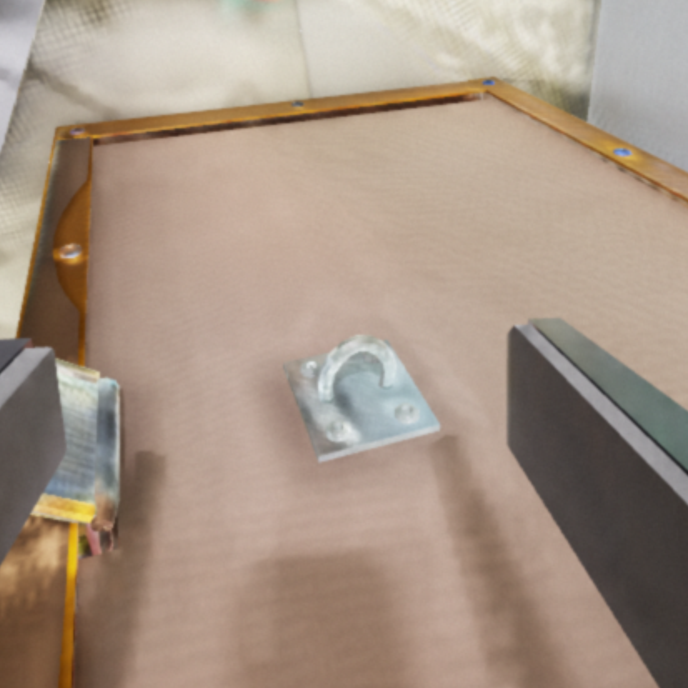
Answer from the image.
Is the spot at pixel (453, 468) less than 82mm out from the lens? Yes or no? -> No.
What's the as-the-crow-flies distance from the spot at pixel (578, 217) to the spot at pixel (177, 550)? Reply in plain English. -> About 171mm, straight-line.
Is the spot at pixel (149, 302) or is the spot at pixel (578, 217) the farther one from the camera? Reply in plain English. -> The spot at pixel (578, 217) is farther.
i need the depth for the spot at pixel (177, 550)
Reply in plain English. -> Somewhere near 119mm.
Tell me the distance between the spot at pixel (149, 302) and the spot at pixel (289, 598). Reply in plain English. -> Straight line: 95mm.
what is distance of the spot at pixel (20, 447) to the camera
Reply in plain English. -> Around 64mm.
